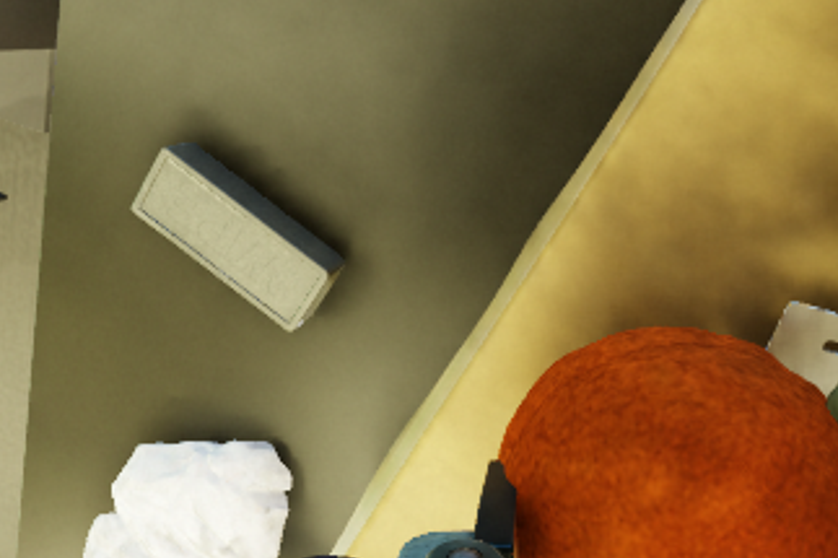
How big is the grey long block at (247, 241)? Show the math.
Real size: about 12.9 cm
Endpoints: (150, 167), (321, 298)
Apparent size = sqrt((321 - 150)^2 + (298 - 167)^2) = 215 px
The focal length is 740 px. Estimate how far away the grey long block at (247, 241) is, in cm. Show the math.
Distance from the camera = focal length * real size / apparent size = 740 * 12.9 / 215 = 44.4 cm
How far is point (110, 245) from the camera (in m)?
0.504
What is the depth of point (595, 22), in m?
0.406
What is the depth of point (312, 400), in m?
0.509
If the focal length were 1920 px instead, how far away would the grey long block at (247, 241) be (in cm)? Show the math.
Distance from the camera = focal length * real size / apparent size = 1920 * 12.9 / 215 = 115.2 cm
